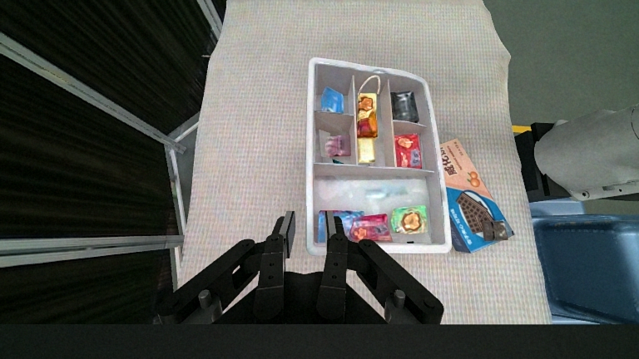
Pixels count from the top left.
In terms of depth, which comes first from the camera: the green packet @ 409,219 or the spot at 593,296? the green packet @ 409,219
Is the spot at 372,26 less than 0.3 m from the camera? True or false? false
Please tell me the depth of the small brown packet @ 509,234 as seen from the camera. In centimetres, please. 38.7 cm
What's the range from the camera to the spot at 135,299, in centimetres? 75.4 cm
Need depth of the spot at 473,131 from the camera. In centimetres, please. 48.7 cm
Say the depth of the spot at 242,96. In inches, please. 20.0 in
